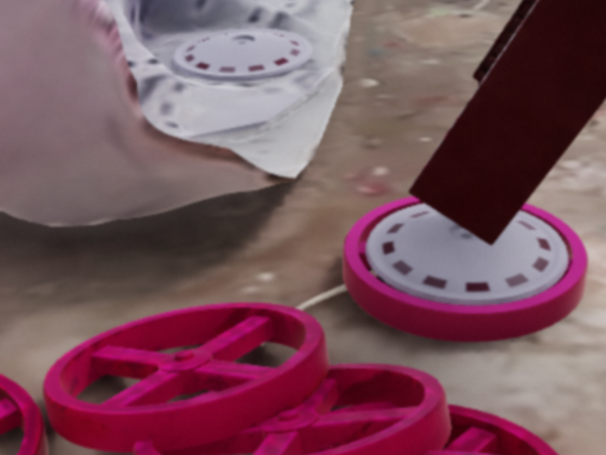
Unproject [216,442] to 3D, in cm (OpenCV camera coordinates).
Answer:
(-1.8, 4.4, 25.0)

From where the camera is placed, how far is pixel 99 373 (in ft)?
0.960

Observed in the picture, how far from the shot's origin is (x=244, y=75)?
44.0cm

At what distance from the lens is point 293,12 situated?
1.683 ft

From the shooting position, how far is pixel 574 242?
0.325 m

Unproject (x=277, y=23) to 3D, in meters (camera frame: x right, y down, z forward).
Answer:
(-0.010, -0.082, 0.491)

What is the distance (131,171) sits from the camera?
1.053ft

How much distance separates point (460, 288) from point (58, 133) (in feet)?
0.356

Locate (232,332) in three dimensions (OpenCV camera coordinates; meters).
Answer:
(-0.017, 0.025, 0.289)

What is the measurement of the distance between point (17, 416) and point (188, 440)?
5.1 centimetres

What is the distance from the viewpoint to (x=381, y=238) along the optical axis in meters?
0.327

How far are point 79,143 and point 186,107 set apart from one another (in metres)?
0.112

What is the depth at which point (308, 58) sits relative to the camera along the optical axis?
455 mm

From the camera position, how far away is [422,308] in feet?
0.981

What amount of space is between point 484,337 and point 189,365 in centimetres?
7.6

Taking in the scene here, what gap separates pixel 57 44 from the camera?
291 millimetres
